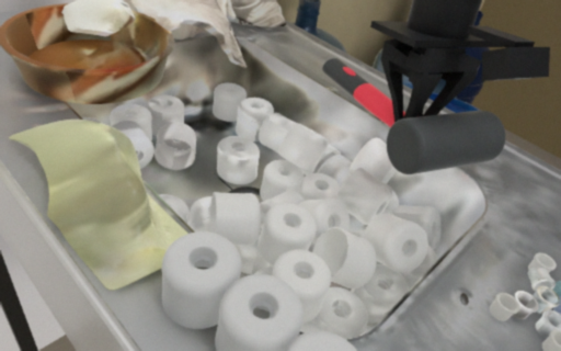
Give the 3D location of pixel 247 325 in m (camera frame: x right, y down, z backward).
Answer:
(-0.021, 0.096, -0.271)

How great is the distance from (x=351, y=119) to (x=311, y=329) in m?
0.324

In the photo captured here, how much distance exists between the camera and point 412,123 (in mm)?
378

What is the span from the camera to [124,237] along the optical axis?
34.7cm

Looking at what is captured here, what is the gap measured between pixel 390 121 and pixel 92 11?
406mm

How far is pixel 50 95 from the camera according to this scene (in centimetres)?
49.6

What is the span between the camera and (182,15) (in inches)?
23.75

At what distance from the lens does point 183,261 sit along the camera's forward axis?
0.300m

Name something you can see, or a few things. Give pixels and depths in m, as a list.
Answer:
- white cap (395, 242): 0.453 m
- pale yellow sheet (84, 174): 0.361 m
- round container (139, 48): 0.623 m

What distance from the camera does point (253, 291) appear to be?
291 millimetres

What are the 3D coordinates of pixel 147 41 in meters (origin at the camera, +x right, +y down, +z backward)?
(-0.192, -0.193, -0.612)

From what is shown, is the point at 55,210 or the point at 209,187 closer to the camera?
the point at 55,210

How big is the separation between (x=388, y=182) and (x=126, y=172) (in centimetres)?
38.8

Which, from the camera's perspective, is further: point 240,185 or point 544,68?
point 240,185

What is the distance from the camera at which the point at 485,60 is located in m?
0.323

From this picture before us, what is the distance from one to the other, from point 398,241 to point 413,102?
0.493ft

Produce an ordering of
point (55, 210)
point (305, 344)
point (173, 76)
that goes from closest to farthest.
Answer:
point (305, 344) → point (55, 210) → point (173, 76)

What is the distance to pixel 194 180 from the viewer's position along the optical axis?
624 millimetres
